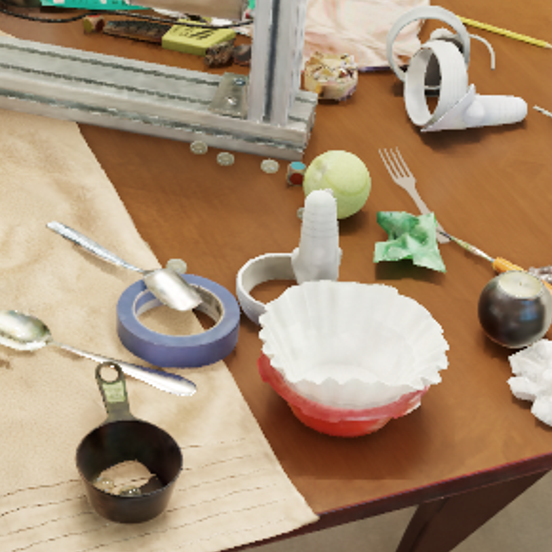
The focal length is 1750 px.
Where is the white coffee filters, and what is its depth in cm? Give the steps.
Position in the image: (368, 332)
Endpoints: (261, 338), (443, 353)
Size in pixels = sqrt((443 - 261)^2 + (353 - 338)^2) = 183 px
True size: about 15.2 cm
Depth = focal length * true size / size in pixels = 1750 * 15.2 / 183 = 145.4 cm
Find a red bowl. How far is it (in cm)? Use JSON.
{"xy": [330, 425], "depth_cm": 144.9}
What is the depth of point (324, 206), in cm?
152.2
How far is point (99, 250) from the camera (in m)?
1.61
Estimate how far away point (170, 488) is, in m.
1.34
